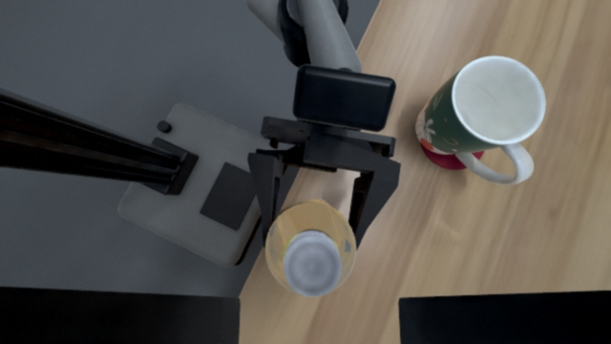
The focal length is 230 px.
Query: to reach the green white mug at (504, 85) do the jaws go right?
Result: Yes.
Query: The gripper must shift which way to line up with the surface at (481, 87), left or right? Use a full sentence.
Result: To reach the surface at (481, 87), the hand has to go right.
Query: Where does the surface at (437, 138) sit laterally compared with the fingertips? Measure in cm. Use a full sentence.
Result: Seen from the wrist camera, the surface at (437, 138) is offset from the fingertips by 14.2 centimeters to the right.
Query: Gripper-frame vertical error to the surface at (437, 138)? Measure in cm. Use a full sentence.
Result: The up/down offset of the surface at (437, 138) from the tool axis, in the end effector's frame, is 10.8 centimeters up.
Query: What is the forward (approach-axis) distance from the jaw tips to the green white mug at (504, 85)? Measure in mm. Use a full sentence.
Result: The remaining forward travel before the fingers are even with the green white mug at (504, 85) is 151 millimeters.
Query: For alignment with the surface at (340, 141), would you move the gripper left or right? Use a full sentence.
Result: For alignment with the surface at (340, 141), the direction of travel is right.
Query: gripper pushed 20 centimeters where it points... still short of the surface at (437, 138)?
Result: No.
